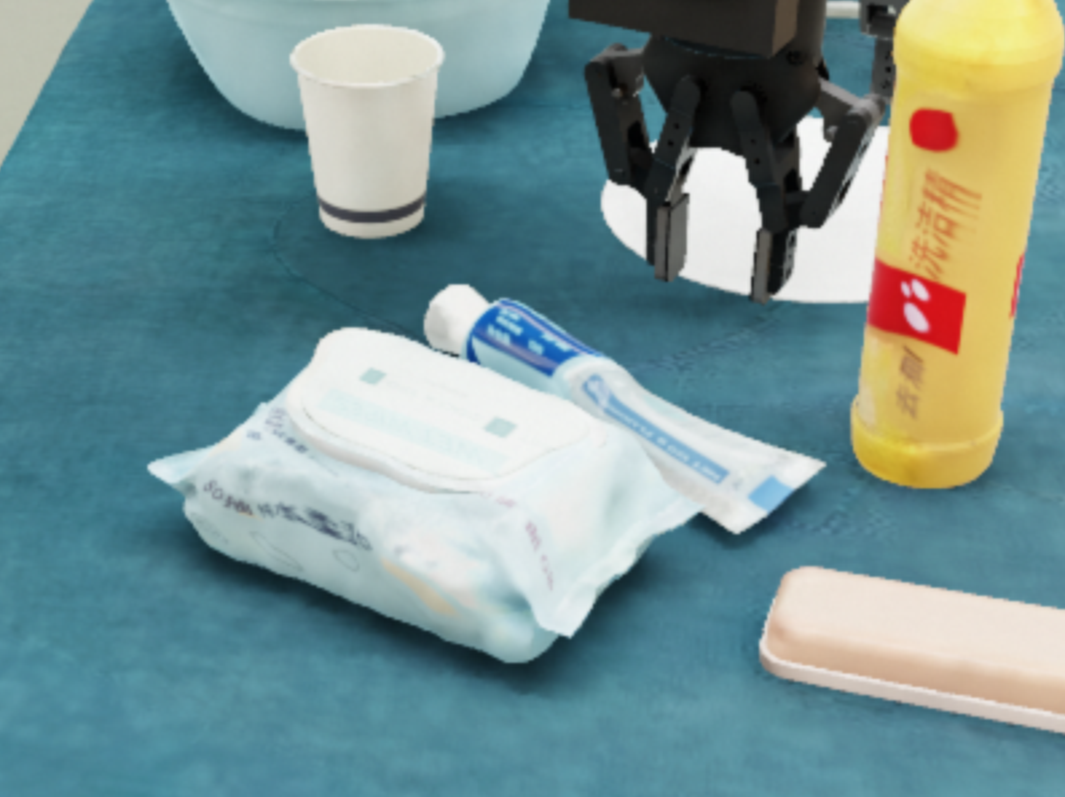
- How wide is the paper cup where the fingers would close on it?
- 0.063 m wide.
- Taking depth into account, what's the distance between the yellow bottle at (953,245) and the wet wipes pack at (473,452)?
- Just about 0.204 m.
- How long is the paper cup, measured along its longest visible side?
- I'd guess 0.105 m.
